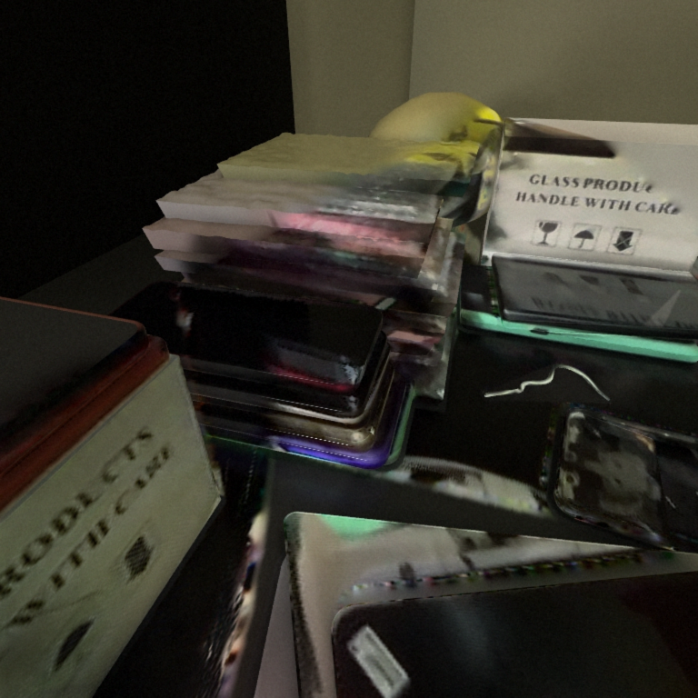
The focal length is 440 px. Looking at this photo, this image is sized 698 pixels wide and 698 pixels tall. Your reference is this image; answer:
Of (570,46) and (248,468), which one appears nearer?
(248,468)

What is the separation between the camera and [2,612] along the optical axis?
11.5cm

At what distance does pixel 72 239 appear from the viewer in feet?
1.40

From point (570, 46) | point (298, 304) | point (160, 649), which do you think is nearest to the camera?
point (160, 649)

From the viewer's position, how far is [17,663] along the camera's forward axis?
12.3 centimetres

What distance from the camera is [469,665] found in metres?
0.14

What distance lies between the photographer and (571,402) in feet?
0.91

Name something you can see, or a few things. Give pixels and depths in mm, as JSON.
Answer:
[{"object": "white carton", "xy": [636, 167], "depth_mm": 346}, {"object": "piled phone", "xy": [298, 338], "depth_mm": 231}, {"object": "plastic-wrapped package", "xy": [452, 177], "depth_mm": 309}]

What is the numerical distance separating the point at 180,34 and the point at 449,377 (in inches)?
19.72

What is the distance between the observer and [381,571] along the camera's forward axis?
0.17 metres

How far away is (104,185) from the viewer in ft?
1.47

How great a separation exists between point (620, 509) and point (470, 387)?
0.11 m

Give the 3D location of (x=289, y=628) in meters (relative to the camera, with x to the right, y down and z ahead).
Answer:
(-0.021, 0.098, 0.156)

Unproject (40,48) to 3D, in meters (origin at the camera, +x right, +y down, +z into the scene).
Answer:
(-0.255, -0.248, 0.365)

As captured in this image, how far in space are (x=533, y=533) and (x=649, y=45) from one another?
1626mm

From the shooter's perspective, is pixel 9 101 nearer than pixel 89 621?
No

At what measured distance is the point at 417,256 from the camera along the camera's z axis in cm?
26.7

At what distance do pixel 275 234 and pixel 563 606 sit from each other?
0.25 meters
